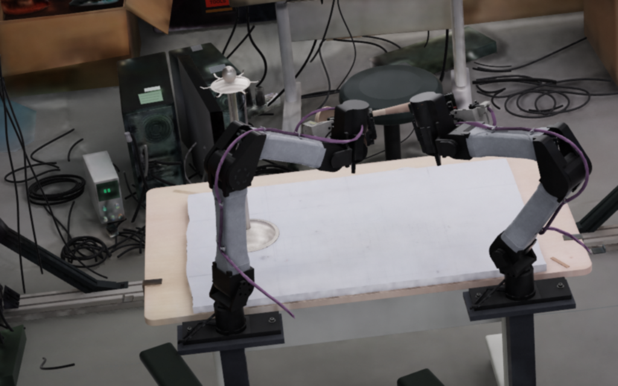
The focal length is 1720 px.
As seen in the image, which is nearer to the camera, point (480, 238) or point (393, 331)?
point (480, 238)

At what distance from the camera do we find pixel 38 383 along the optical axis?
4675 millimetres

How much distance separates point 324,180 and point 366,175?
101 mm

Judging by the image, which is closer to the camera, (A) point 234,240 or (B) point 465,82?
(A) point 234,240

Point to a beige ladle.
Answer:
(395, 110)

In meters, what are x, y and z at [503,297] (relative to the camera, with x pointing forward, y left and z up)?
(3.649, -0.412, -0.222)

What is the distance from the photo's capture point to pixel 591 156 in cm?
546.6

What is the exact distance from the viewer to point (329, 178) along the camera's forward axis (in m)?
4.234

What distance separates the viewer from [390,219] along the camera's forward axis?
13.111 feet

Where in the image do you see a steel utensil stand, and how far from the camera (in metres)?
(231, 81), 3.786 metres

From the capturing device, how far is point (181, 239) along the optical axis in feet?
13.260

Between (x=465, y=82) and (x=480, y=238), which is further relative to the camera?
(x=465, y=82)

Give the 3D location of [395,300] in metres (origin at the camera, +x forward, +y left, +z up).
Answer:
(4.150, -0.208, -0.259)

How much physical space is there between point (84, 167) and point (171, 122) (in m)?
0.363

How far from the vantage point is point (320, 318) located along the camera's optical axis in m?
4.159

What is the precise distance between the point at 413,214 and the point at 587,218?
3.775 feet

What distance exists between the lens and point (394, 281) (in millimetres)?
3762

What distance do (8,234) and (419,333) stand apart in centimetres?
119.1

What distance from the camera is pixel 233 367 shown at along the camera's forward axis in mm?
3661
